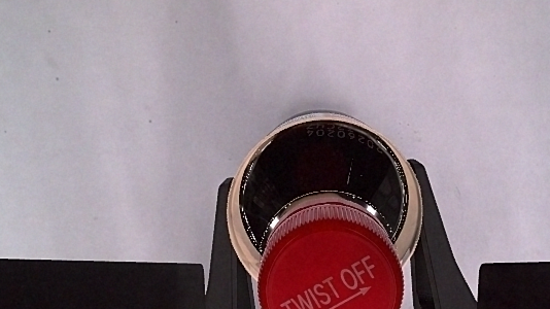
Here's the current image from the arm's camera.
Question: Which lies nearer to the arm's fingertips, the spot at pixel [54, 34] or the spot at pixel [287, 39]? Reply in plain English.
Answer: The spot at pixel [287, 39], it's closer.

